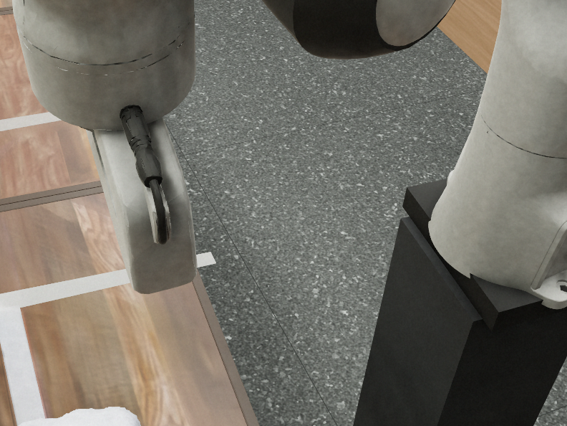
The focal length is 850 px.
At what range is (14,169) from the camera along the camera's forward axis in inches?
41.26

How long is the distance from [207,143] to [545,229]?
1.600 metres

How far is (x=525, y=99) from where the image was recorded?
658 mm

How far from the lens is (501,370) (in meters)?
0.841

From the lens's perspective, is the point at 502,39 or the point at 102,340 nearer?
the point at 502,39

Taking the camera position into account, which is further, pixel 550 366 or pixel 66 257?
pixel 66 257

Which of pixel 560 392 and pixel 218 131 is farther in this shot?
pixel 218 131

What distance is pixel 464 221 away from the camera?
2.485 ft

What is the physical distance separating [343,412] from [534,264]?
99.2cm

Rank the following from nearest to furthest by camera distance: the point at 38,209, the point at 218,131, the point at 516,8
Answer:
the point at 516,8
the point at 38,209
the point at 218,131

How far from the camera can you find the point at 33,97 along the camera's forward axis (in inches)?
45.62

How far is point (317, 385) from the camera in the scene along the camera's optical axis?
170.4 centimetres

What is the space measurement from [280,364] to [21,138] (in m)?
0.826

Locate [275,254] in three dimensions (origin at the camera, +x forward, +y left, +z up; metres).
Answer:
(1.964, 0.017, -0.095)

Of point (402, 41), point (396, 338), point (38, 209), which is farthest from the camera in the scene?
point (38, 209)

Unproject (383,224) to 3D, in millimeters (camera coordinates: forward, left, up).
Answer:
(2067, -242, -27)

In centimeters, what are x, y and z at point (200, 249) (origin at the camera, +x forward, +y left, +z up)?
(195.6, 19.1, -8.5)

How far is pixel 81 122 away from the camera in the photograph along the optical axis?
16.91 inches

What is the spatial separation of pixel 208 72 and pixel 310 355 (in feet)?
3.453

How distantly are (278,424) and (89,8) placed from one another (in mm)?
1352

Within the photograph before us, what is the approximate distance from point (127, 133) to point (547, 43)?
1.174ft

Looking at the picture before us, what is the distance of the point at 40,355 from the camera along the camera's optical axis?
0.847 meters

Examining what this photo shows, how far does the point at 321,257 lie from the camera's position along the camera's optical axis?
1.969 metres
